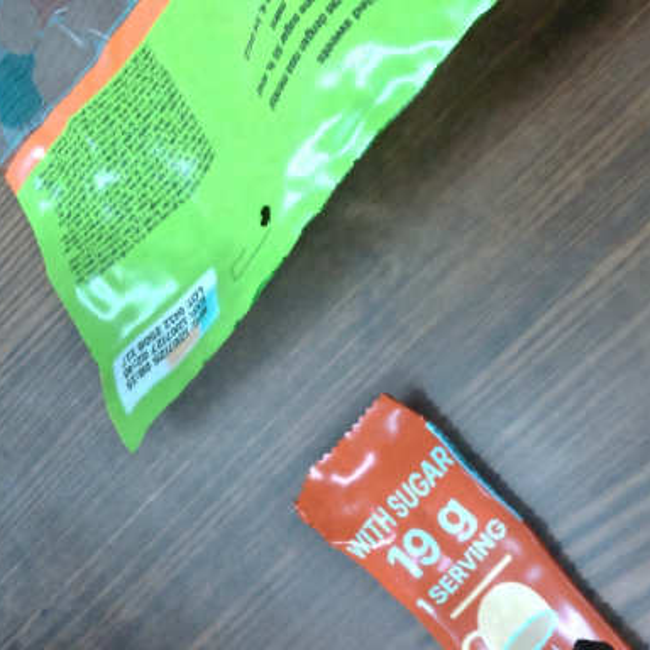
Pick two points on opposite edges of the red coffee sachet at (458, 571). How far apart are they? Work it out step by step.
Actual size ≈ 3.2 cm
Edge pixels: (416, 616), (516, 511)
Size in pixels = √((516 − 416)² + (616 − 511)²) = 145 px
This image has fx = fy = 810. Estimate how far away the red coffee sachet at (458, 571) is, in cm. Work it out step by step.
Depth = focal length × actual size ÷ size in pixels = 810 × 3.2 ÷ 145 = 17.9 cm
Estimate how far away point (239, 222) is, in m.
0.185
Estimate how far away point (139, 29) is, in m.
0.202
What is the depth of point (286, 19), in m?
0.168
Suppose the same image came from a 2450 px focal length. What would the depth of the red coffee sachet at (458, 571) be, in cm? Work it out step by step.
Depth = focal length × actual size ÷ size in pixels = 2450 × 3.2 ÷ 145 = 54.1 cm
